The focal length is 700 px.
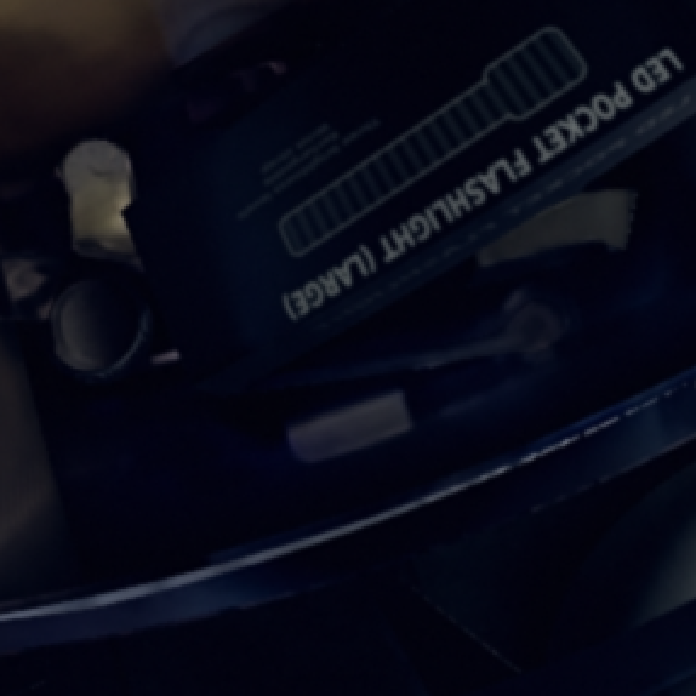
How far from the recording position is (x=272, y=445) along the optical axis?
27.3 centimetres

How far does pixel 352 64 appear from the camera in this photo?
0.711 ft

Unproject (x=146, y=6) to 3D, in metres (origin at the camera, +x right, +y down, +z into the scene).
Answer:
(-0.074, -0.127, 0.229)

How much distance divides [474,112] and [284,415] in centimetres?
13.9

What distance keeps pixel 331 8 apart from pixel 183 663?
0.636 metres

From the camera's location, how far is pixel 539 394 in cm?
28.0

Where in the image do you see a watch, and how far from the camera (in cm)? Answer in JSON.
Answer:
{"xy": [78, 338], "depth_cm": 26.7}

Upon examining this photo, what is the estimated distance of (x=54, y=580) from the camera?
0.734 feet

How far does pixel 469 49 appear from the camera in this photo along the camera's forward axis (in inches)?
7.88

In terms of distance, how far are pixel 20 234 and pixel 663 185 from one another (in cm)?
30.4

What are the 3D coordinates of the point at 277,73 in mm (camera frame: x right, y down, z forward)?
(-30, -120, 286)

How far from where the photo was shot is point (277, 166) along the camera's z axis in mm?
228

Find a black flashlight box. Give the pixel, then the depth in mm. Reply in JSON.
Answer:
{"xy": [510, 49], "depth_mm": 195}

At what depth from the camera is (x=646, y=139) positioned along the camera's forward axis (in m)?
0.204

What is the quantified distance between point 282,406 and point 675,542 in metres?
0.372

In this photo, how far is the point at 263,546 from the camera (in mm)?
150
